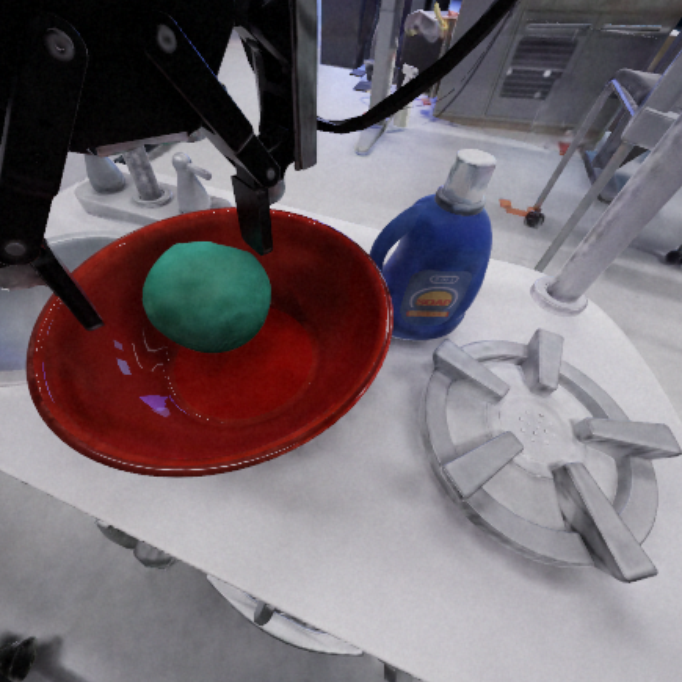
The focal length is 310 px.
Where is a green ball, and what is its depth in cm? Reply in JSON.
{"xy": [226, 289], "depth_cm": 14.9}
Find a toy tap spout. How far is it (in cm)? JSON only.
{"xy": [138, 160], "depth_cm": 26.8}
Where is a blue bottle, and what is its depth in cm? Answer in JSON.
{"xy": [441, 262], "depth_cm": 17.3}
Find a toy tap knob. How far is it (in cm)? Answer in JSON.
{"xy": [198, 195], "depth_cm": 27.6}
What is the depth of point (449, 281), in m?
0.185
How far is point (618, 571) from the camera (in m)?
0.134
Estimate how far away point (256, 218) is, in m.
0.154
